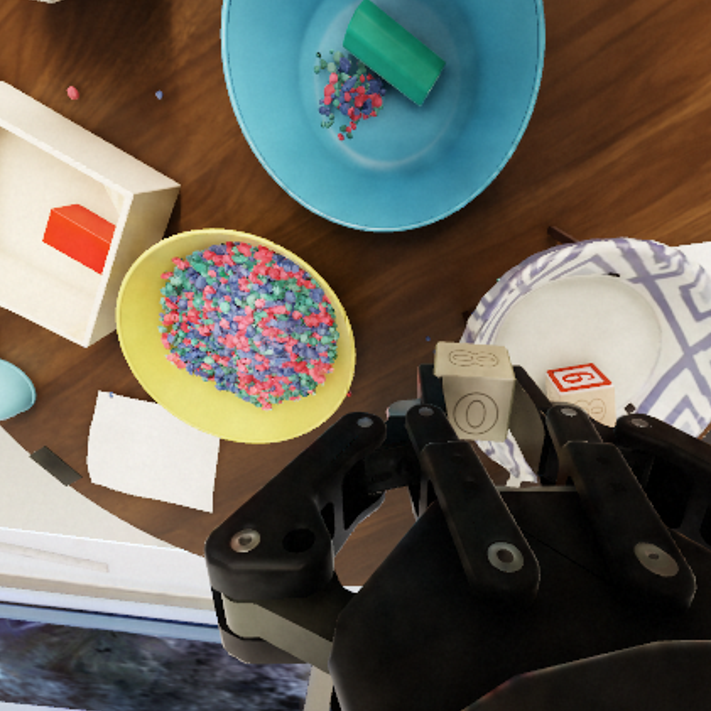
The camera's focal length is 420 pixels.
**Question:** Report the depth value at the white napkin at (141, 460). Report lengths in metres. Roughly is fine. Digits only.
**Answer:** 0.47

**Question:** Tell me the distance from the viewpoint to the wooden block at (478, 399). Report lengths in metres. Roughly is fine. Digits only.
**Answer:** 0.15

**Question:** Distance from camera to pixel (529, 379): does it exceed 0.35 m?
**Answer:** Nope.

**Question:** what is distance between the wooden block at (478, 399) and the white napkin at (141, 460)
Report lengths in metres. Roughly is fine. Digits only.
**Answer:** 0.43

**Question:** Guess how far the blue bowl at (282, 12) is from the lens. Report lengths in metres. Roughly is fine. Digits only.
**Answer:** 0.25

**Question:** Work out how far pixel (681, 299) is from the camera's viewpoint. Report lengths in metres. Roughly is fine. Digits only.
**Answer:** 0.21

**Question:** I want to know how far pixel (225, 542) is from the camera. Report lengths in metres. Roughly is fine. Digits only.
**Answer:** 0.08

